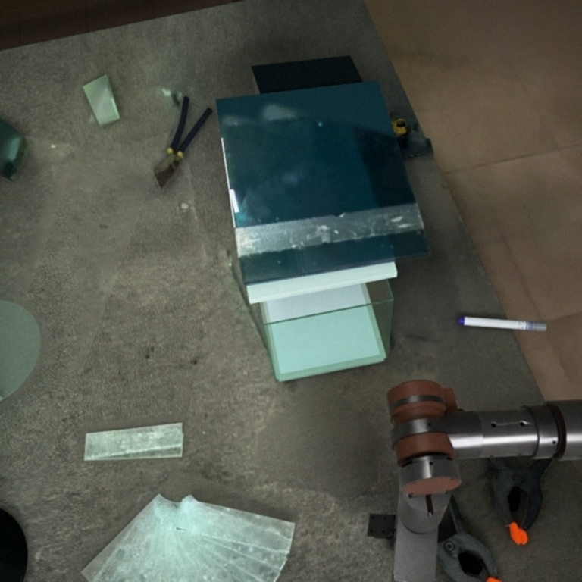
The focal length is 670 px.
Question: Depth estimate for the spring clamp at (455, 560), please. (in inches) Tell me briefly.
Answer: About 33.7 in from the camera.

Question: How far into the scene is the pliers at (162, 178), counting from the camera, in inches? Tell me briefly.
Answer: 49.4 in.

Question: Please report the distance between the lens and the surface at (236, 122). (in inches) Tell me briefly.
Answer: Approximately 41.4 in.

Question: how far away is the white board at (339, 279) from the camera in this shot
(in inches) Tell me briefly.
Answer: Around 35.3 in.

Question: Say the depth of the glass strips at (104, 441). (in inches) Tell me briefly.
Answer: Estimated at 39.2 in.

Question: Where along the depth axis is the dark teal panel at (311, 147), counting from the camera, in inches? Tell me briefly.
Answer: About 39.8 in from the camera.

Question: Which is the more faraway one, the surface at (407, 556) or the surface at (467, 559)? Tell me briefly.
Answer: the surface at (467, 559)

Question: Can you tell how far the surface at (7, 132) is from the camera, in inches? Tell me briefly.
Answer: Around 52.2 in.

